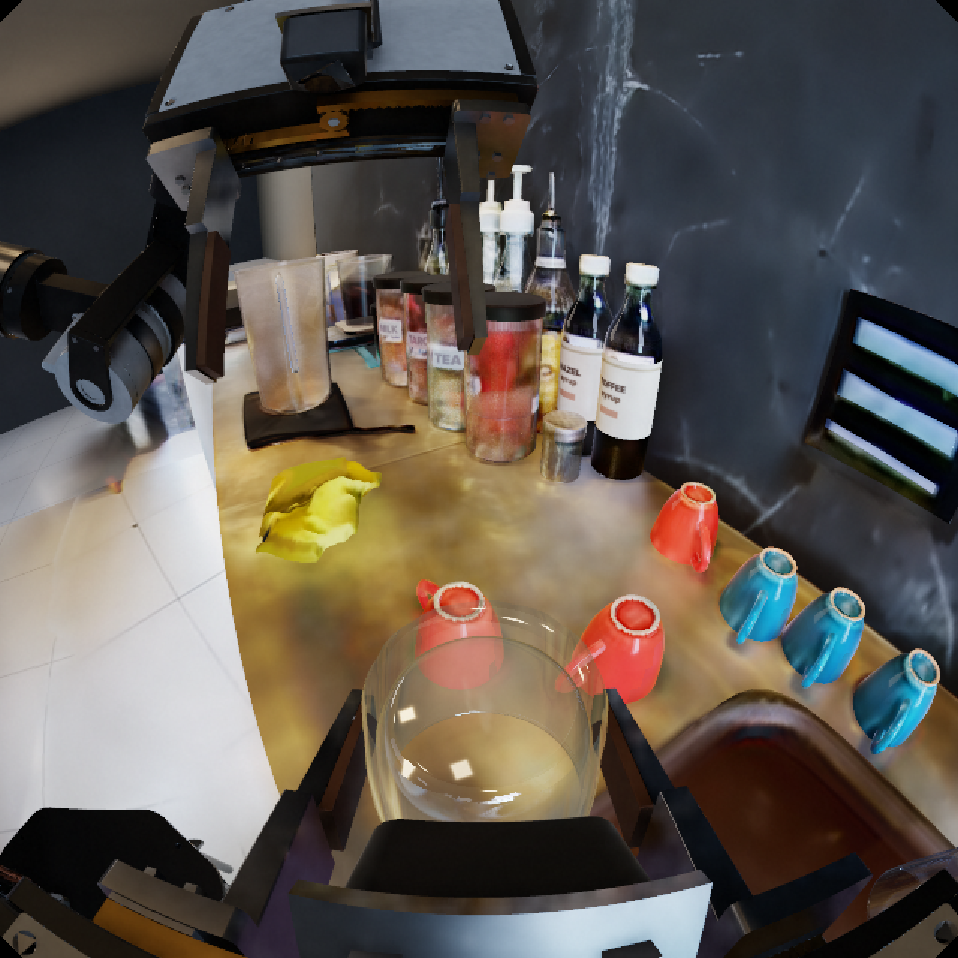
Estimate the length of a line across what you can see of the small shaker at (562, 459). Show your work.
Physical span: about 4.2 cm
Edges: (541, 457), (580, 462)
Span in the image = sqrt((580 - 541)^2 + (462 - 457)^2) = 39 px
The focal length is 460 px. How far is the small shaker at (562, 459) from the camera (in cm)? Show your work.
Distance = focal length * physical span / span in the image = 460 * 4.2 / 39 = 49.5 cm
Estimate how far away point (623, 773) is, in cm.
8.5
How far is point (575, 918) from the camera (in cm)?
1.8
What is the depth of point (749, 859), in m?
0.161
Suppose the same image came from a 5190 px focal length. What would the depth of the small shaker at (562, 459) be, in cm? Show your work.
Distance = focal length * physical span / span in the image = 5190 * 4.2 / 39 = 558.9 cm
